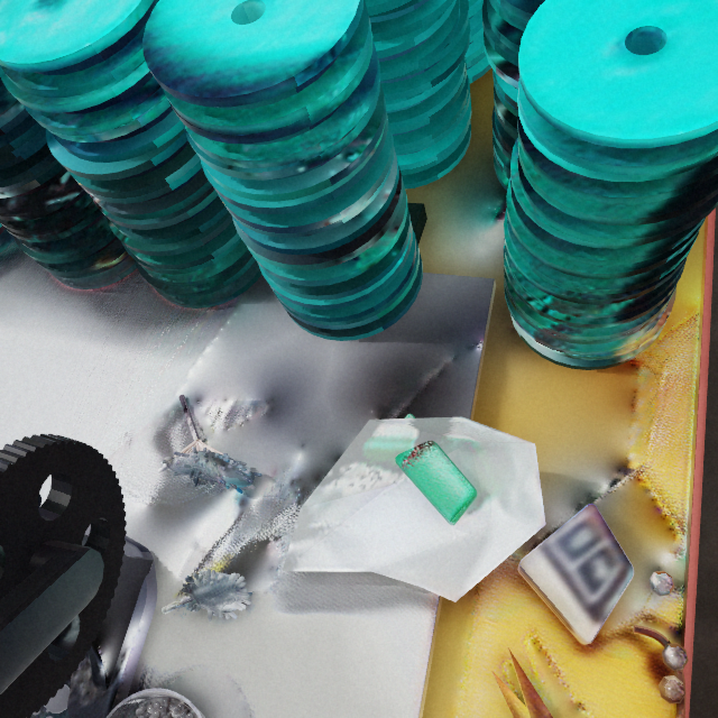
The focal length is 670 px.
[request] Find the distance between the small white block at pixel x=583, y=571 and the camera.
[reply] Roughly 26.6 centimeters.
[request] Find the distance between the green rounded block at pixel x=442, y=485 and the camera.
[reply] Roughly 27.8 centimeters.
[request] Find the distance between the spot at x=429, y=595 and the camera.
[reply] Roughly 27.7 centimeters.
